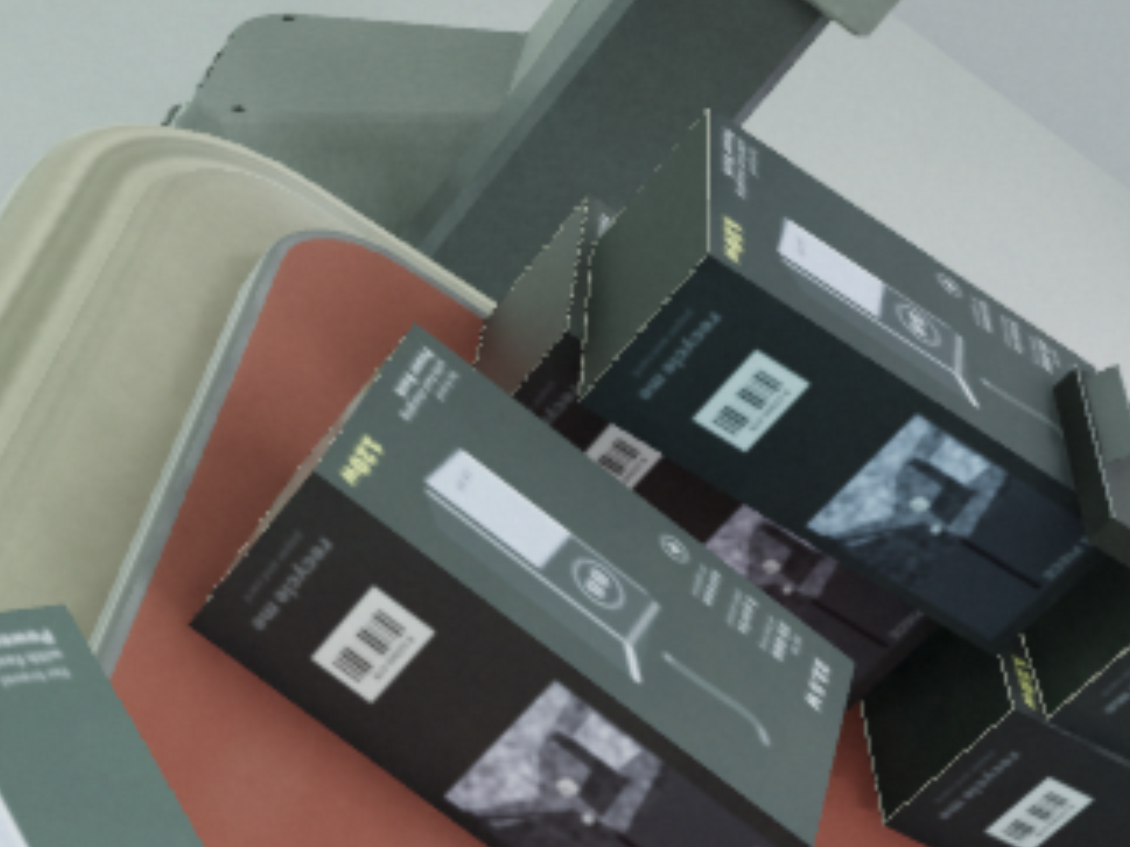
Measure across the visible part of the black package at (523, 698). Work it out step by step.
True span ≈ 11.8 cm
Edges: (439, 811), (662, 515)
Span in the image = √((662 - 439)² + (811 - 515)²) = 371 px
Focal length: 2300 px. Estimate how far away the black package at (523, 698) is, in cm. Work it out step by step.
Depth = focal length × true span / span in the image = 2300 × 11.8 / 371 = 73.2 cm
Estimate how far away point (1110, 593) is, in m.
0.790
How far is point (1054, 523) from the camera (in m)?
0.765
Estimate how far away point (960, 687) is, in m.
0.815
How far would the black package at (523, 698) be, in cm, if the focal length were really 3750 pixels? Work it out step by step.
Depth = focal length × true span / span in the image = 3750 × 11.8 / 371 = 119.3 cm
